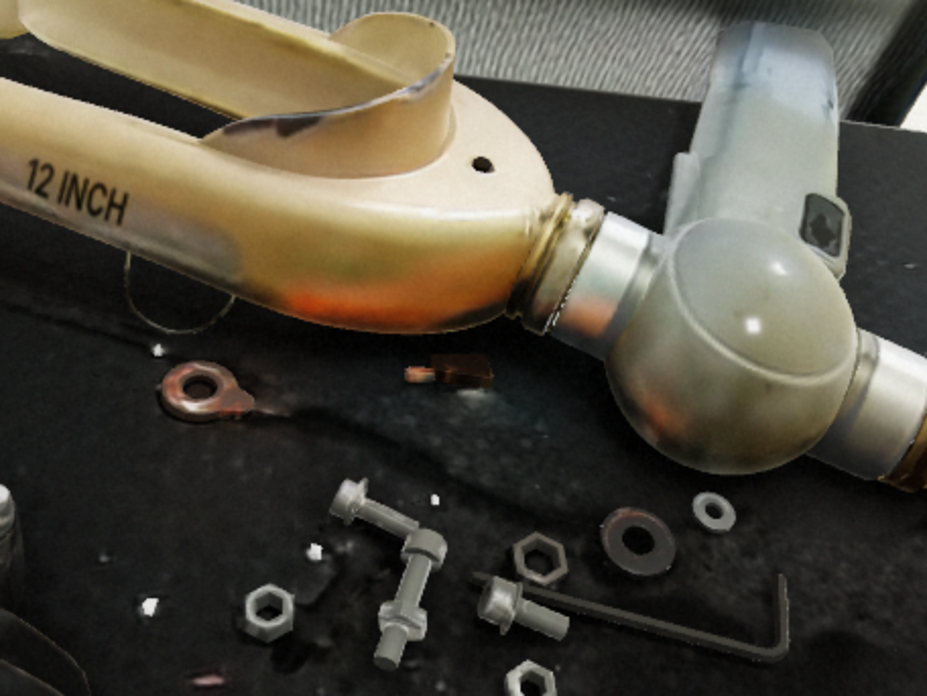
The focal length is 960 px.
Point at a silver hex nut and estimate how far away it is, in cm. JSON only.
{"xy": [271, 597], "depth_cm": 21.2}
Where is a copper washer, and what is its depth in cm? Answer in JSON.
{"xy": [196, 410], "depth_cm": 24.4}
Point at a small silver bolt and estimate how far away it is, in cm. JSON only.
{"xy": [356, 501], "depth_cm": 22.7}
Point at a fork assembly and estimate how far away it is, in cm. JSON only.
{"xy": [326, 206], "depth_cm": 23.6}
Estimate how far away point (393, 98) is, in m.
0.236
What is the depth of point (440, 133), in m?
0.262
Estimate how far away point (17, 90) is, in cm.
24.1
